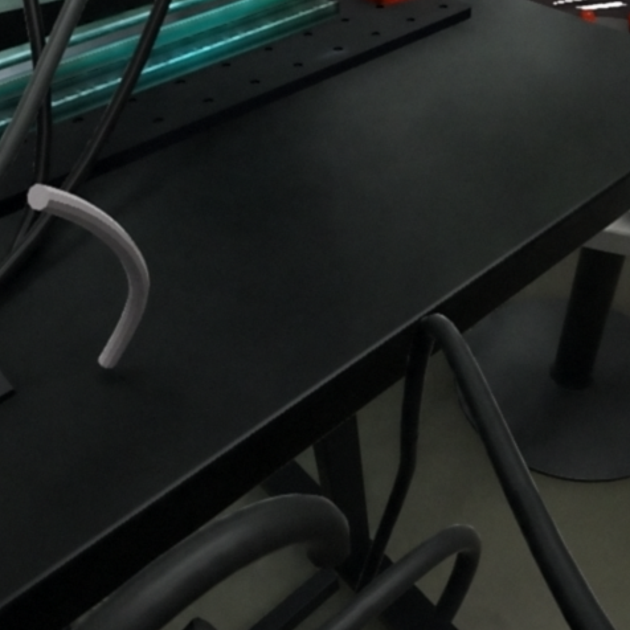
[INFO] distance from camera to the spot at pixel (436, 229): 9.3 in
[INFO] the spot at pixel (203, 89) distance from viewpoint: 12.5 in
[INFO] camera-to-spot at pixel (339, 109) distance: 12.0 in
[INFO] the spot at pixel (175, 17) depth (from camera): 12.4 in
[INFO] camera-to-spot at pixel (479, 193) distance: 9.8 in
[INFO] foreground pick, the spot at pixel (5, 215) vs the spot at pixel (5, 479): The spot at pixel (5, 479)
